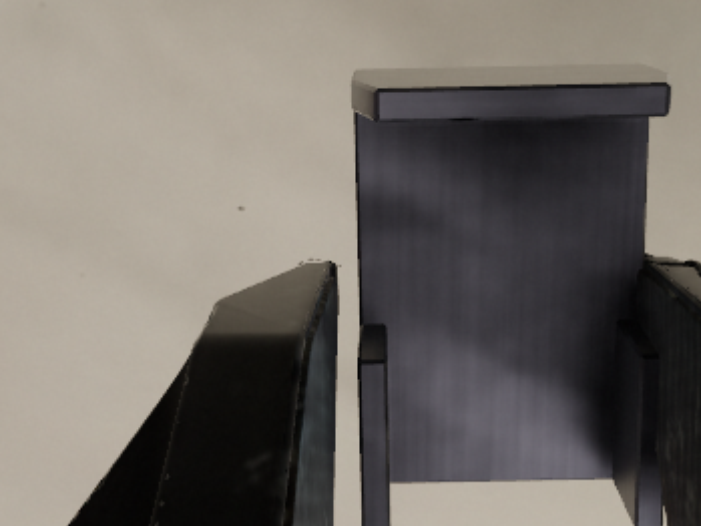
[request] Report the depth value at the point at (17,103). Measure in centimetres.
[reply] 23.7 centimeters
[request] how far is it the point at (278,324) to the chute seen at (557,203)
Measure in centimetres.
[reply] 3.3 centimeters
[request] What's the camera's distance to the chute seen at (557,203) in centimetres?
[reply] 10.0 centimeters
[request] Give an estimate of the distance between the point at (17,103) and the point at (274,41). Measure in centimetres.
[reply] 6.0 centimeters
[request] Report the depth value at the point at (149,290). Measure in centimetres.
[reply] 26.4 centimeters
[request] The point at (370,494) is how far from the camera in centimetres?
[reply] 9.7 centimeters
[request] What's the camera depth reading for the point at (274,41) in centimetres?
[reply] 21.5 centimeters
